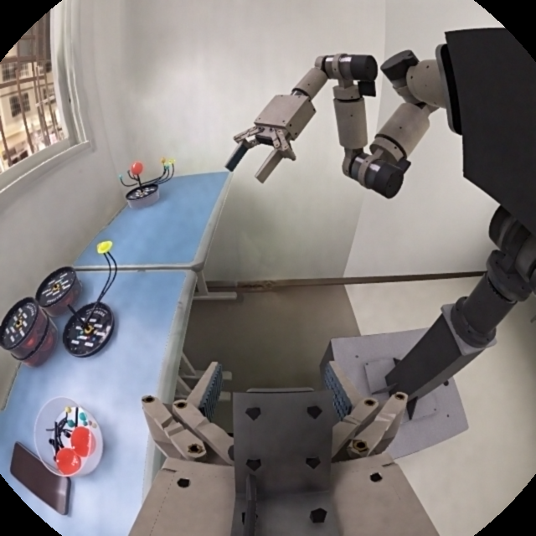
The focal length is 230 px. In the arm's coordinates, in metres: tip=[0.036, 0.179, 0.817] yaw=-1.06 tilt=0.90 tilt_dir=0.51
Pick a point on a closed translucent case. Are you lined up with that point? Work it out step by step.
Closed translucent case: pixel (46, 348)
Spot straight below the gripper: (268, 445)
Error right in the picture ≈ -0.425 m
Error up in the picture ≈ 0.029 m
Picture right, in the arm's axes = (cos(yaw), sin(yaw)) = (cos(-1.06), sin(-1.06)) = (0.489, -0.872)
Picture up, in the arm's axes = (-sin(yaw), cos(yaw)) = (0.872, 0.489)
Move = error right × picture right + error up × picture up = -0.425 × (0.489, -0.872) + 0.029 × (0.872, 0.489) = (-0.183, 0.385) m
Target = tip + move = (0.036, 0.179) + (-0.183, 0.385) = (-0.147, 0.564) m
Distance to move = √((-0.183)² + 0.385²) = 0.426 m
Lined up (within 0.02 m)? 0.426 ≥ 0.02, so no
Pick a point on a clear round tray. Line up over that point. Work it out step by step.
Clear round tray: pixel (51, 409)
Spot straight below the gripper: (268, 445)
Error right in the picture ≈ -0.347 m
Error up in the picture ≈ -0.076 m (measured parallel to the ground, though from here the point appears above the landing spot)
Picture right, in the arm's axes = (cos(yaw), sin(yaw)) = (cos(-1.06), sin(-1.06)) = (0.489, -0.872)
Picture up, in the arm's axes = (-sin(yaw), cos(yaw)) = (0.872, 0.489)
Move = error right × picture right + error up × picture up = -0.347 × (0.489, -0.872) + (-0.076) × (0.872, 0.489) = (-0.236, 0.265) m
Target = tip + move = (0.036, 0.179) + (-0.236, 0.265) = (-0.200, 0.444) m
Distance to move = √((-0.236)² + 0.265²) = 0.355 m
Lined up already (within 0.02 m)? 0.355 ≥ 0.02, so no
